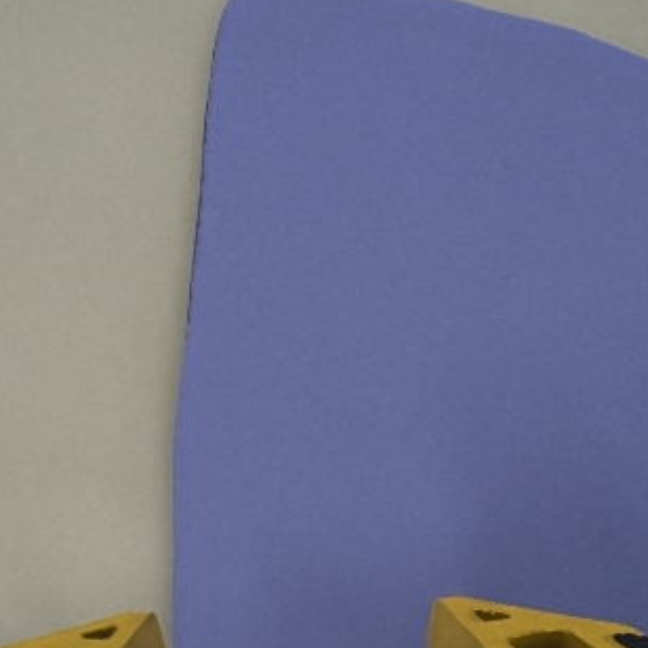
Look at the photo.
Could you estimate how far the spot at x=207, y=268 is from the camera? Use centimetres.
Answer: about 18.0cm
the depth at the spot at x=512, y=495? Use centimetres.
Answer: about 16.1cm
Determine whether the spot at x=520, y=520 is located at a distance greater than 10cm from the camera.
Answer: yes
Please compute the straight-line distance between the spot at x=280, y=350 and the spot at x=554, y=415. Use centimetres.
Answer: about 10.2cm
is the camera less than 10cm away from the spot at x=615, y=297
Answer: no
Along the viewing direction, how far away is the spot at x=280, y=350? Use centimetres.
Answer: about 17.1cm
Along the viewing direction, how far away is the spot at x=619, y=388? Use centimetres.
Answer: about 17.9cm
Is the spot at x=554, y=415 nearer than 7.6cm to the camera or not?
Answer: no
